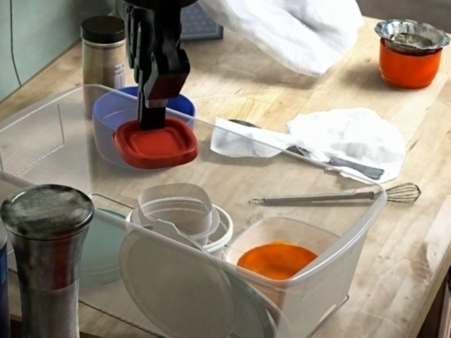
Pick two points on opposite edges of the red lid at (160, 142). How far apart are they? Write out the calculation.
True size ≈ 7.0 cm
Opposite edges: (115, 147), (197, 139)
Apparent size = √((197 − 115)² + (147 − 139)²) = 82 px
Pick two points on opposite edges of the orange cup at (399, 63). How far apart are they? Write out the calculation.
True size ≈ 7.1 cm
Opposite edges: (378, 60), (438, 70)
Apparent size = √((438 − 378)² + (70 − 60)²) = 61 px
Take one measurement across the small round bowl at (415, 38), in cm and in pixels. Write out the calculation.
True size ≈ 8.6 cm
Opposite edges: (374, 30), (447, 45)
Apparent size = √((447 − 374)² + (45 − 30)²) = 75 px
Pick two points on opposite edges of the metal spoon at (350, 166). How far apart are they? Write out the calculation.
True size ≈ 5.8 cm
Opposite edges: (329, 161), (382, 175)
Apparent size = √((382 − 329)² + (175 − 161)²) = 55 px
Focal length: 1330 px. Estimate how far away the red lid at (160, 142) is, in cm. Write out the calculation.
Depth = focal length × true size ÷ apparent size = 1330 × 7.0 ÷ 82 = 113.5 cm
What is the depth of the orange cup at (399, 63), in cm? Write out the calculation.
Depth = focal length × true size ÷ apparent size = 1330 × 7.1 ÷ 61 = 154.8 cm
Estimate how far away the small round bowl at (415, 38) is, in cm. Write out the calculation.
Depth = focal length × true size ÷ apparent size = 1330 × 8.6 ÷ 75 = 152.5 cm
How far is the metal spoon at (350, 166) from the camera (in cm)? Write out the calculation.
Depth = focal length × true size ÷ apparent size = 1330 × 5.8 ÷ 55 = 140.3 cm
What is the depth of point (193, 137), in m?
1.140
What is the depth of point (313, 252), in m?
1.190
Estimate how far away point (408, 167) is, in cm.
140.9
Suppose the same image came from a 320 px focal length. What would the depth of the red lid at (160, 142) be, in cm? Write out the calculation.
Depth = focal length × true size ÷ apparent size = 320 × 7.0 ÷ 82 = 27.3 cm
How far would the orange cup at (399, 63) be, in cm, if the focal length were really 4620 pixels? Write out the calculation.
Depth = focal length × true size ÷ apparent size = 4620 × 7.1 ÷ 61 = 537.7 cm
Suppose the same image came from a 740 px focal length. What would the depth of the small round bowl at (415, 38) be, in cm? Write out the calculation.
Depth = focal length × true size ÷ apparent size = 740 × 8.6 ÷ 75 = 84.9 cm
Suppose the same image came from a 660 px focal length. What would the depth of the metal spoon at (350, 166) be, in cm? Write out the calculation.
Depth = focal length × true size ÷ apparent size = 660 × 5.8 ÷ 55 = 69.6 cm
